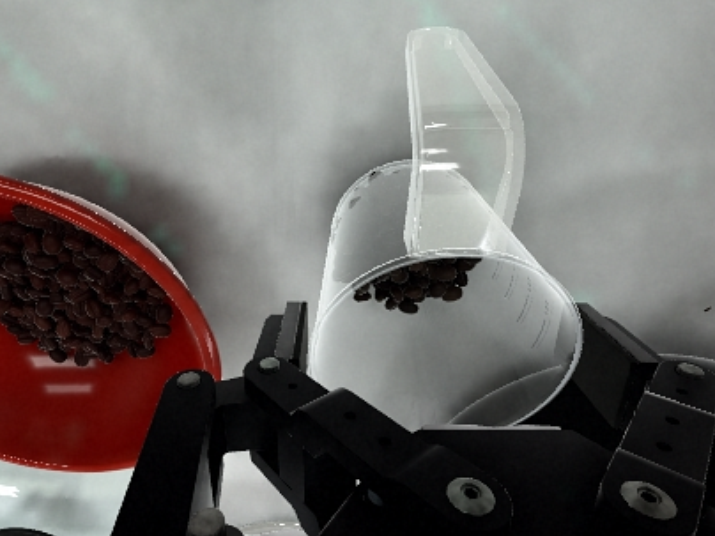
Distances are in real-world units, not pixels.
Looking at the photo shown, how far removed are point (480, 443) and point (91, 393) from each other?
0.731 feet

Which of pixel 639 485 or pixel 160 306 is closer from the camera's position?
pixel 639 485

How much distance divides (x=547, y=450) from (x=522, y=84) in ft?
0.460

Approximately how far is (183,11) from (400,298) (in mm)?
135

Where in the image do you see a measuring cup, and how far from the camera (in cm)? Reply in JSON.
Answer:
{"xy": [427, 361], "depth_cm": 19.0}

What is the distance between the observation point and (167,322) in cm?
21.7

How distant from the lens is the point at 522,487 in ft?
0.277

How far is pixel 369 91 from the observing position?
0.180 m

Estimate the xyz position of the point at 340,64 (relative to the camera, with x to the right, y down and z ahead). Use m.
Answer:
(-0.007, -0.077, 0.174)

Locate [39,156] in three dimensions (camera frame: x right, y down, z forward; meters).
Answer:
(-0.137, -0.048, 0.186)

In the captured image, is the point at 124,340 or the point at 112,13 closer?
the point at 112,13

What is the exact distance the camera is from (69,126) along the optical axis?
180 millimetres

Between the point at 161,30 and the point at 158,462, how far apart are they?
15.1cm

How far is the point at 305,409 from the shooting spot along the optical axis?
0.303 feet

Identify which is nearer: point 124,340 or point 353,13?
point 353,13

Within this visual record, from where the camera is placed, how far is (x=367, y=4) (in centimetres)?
16.3

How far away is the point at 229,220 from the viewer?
208 mm

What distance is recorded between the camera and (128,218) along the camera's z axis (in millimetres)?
204
